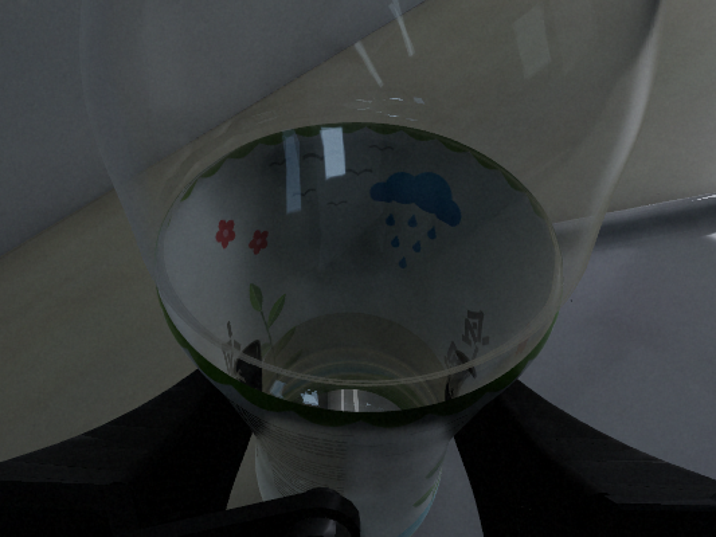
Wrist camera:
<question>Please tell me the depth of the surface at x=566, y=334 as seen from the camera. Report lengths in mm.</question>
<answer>214</answer>
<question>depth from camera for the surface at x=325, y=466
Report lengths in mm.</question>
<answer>73</answer>
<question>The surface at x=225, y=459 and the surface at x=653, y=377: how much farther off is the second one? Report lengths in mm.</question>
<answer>99</answer>
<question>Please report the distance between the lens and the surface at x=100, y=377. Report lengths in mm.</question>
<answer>278</answer>
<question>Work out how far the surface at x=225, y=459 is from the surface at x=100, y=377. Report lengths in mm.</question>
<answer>240</answer>
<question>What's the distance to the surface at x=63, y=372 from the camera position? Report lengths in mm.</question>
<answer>289</answer>
